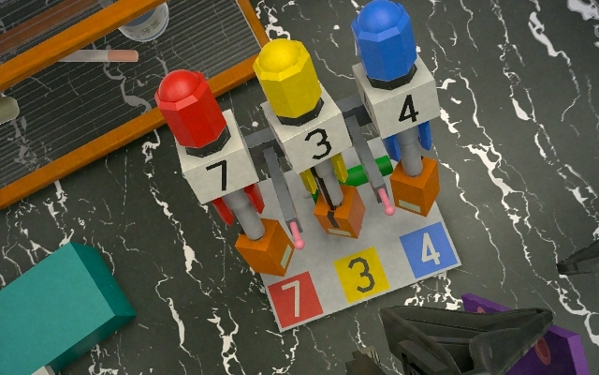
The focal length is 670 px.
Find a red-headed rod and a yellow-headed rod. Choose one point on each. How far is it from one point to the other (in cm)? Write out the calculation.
Red-headed rod: at (192, 96), depth ~ 43.4 cm
Yellow-headed rod: at (286, 89), depth ~ 43.5 cm
Gap in the image plane ~ 6.1 cm
Depth gap = 43.5 - 43.4 = 0.1 cm
Total distance = sqrt(gap in the image plane**2 + depth gap**2) = sqrt(6.1**2 + 0.1**2) = 6.1 cm
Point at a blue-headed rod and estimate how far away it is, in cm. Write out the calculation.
Position in the image: (388, 37)
Opposite edges: (357, 51), (413, 35)
Span in the image = sqrt((413 - 357)**2 + (51 - 35)**2) = 58 px
True span ~ 3.8 cm
Depth = focal length * true span / span in the image = 670 * 3.8 / 58 = 43.9 cm
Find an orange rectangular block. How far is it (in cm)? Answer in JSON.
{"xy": [334, 224], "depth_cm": 57.3}
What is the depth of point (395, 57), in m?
0.440
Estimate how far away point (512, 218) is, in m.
0.666
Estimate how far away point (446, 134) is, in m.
0.689
